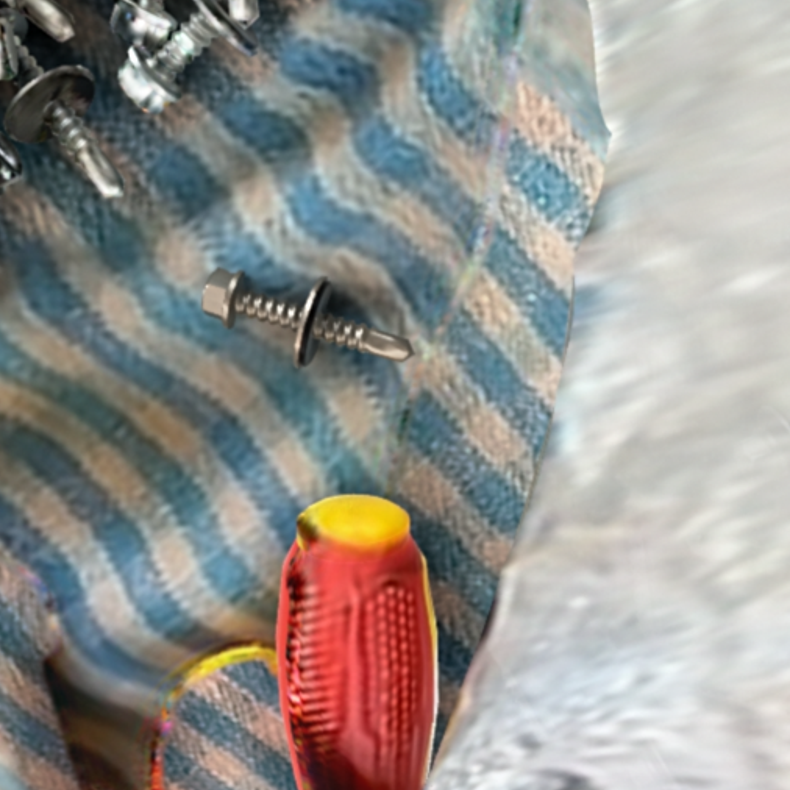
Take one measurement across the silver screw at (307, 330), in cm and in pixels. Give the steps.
Real size ≈ 1.1 cm
Edge pixels: (304, 366), (311, 290)
Apparent size = sqrt((311 - 304)^2 + (366 - 290)^2) = 76 px
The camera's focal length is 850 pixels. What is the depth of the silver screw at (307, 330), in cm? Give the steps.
Distance = focal length * real size / apparent size = 850 * 1.1 / 76 = 12.3 cm
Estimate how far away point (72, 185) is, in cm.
12.4
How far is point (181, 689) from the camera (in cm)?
14.7
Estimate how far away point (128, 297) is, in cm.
12.5
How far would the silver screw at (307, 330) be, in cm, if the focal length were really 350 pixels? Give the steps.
Distance = focal length * real size / apparent size = 350 * 1.1 / 76 = 5.1 cm
